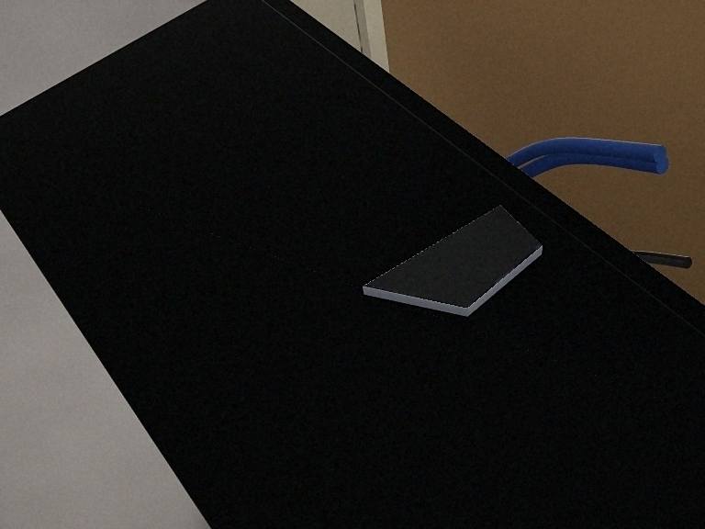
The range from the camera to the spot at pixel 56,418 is 938 mm.
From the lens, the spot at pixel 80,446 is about 911 mm away.
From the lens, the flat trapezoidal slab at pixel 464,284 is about 328 mm away.
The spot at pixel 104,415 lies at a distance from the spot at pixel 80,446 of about 44 mm.
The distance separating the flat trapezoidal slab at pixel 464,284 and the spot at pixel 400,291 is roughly 27 mm.
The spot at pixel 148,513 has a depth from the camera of 853 mm.
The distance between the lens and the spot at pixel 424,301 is 329 mm.
